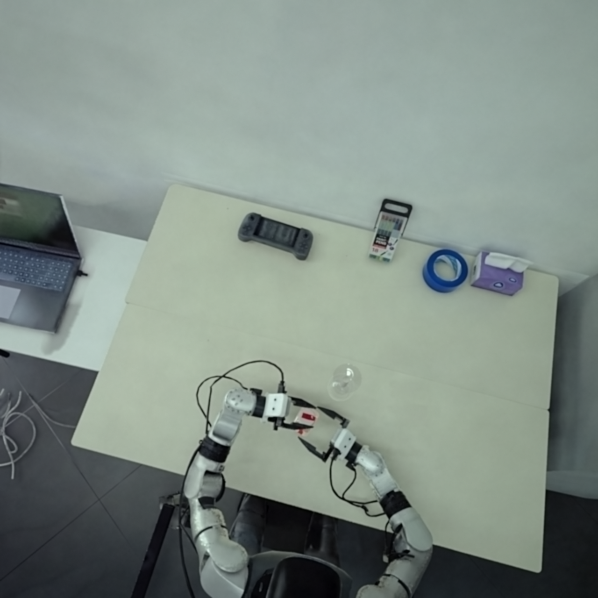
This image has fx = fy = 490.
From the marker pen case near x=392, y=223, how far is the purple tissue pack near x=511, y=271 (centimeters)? 37
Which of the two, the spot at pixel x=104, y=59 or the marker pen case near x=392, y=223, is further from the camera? marker pen case near x=392, y=223
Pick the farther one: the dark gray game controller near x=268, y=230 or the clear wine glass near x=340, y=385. dark gray game controller
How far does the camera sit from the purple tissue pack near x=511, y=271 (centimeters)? 137
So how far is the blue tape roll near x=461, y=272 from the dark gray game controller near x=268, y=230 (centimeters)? 56
